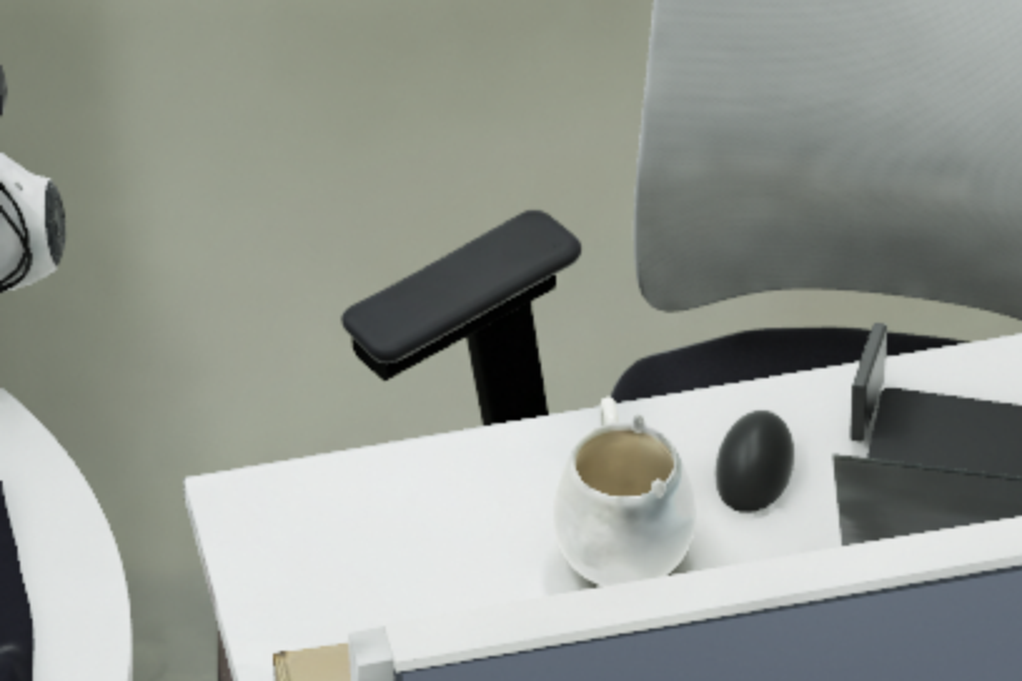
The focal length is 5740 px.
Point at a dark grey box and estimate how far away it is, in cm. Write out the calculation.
Location: (870, 391)
Opposite edges: (849, 440), (886, 328)
Size in the image = sqrt((886 - 849)**2 + (440 - 328)**2) = 118 px
Real size ~ 9.6 cm
Depth = focal length * real size / size in the image = 5740 * 9.6 / 118 = 467.0 cm
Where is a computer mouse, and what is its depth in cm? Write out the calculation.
Location: (765, 444)
Opposite edges: (716, 461), (794, 461)
Size in the image = 794 - 716 = 78 px
Real size ~ 6.3 cm
Depth = focal length * real size / size in the image = 5740 * 6.3 / 78 = 463.6 cm
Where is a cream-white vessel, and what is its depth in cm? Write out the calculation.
Location: (645, 514)
Opposite edges: (581, 575), (668, 438)
Size in the image = sqrt((668 - 581)**2 + (575 - 438)**2) = 162 px
Real size ~ 12.7 cm
Depth = focal length * real size / size in the image = 5740 * 12.7 / 162 = 450.0 cm
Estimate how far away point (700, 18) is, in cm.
482.7
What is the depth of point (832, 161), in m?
4.910
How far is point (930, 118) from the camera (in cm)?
487.6
